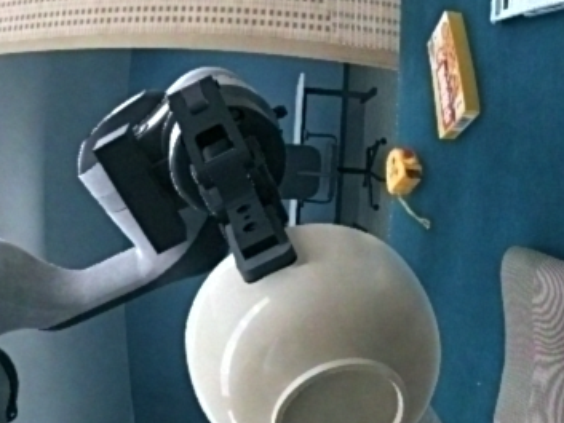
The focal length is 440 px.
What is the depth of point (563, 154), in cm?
29.4
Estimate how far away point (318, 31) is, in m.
0.782
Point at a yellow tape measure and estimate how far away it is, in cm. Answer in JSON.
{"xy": [405, 171], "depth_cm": 62.4}
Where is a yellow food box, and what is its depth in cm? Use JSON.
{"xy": [452, 86], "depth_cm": 46.5}
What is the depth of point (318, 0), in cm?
77.0
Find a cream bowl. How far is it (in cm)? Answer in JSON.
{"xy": [321, 385], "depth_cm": 14.4}
